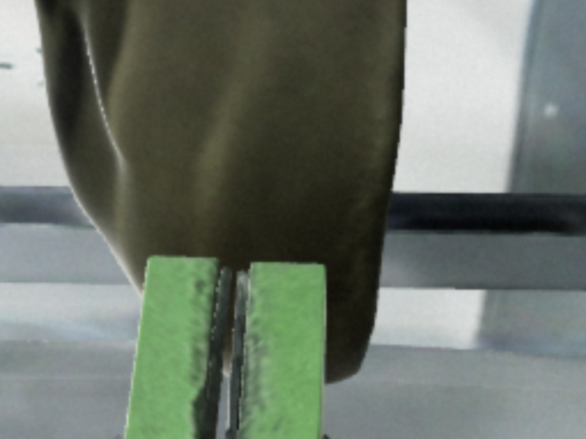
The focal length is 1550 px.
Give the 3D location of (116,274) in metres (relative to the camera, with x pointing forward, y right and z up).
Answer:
(0.330, -0.038, -0.012)

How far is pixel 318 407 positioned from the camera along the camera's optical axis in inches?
5.32

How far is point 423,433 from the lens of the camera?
1.838ft

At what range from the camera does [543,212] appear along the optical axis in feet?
1.104

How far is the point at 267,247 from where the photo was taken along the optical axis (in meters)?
0.182

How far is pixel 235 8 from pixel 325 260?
1.24 inches

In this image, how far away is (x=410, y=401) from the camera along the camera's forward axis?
54.7 centimetres

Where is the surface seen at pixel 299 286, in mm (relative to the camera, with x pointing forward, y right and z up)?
(151, 1, -7)

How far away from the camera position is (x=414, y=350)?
555 mm

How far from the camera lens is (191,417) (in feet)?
0.438

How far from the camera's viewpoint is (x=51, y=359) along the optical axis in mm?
531

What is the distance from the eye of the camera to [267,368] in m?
0.140

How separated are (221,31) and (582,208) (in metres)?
0.174

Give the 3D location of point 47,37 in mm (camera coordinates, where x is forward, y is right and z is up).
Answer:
(198, -31, 23)
